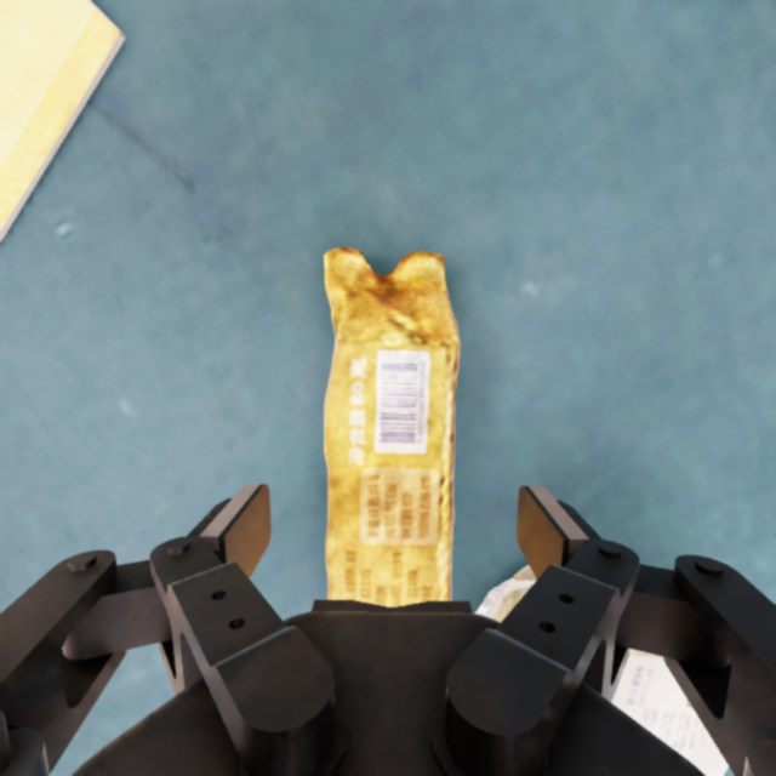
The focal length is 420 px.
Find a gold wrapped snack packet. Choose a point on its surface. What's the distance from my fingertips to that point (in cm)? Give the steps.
Where the fingertips would meet: at (393, 503), depth ~ 14.9 cm
Gold wrapped snack packet: at (365, 421), depth ~ 15.4 cm
Forward = object depth - fingertip depth = 15.4 - 14.9 = 0.5 cm
Right of the fingertips ~ -1.0 cm
Down from the fingertips ~ -2.9 cm
Straight-line distance = sqrt(forward**2 + right**2 + down**2) = sqrt(0.5**2 + (-1.0)**2 + (-2.9)**2) = 3.1 cm
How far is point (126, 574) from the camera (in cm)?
9.7
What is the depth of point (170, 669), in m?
0.089
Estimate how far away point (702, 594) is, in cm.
8.2
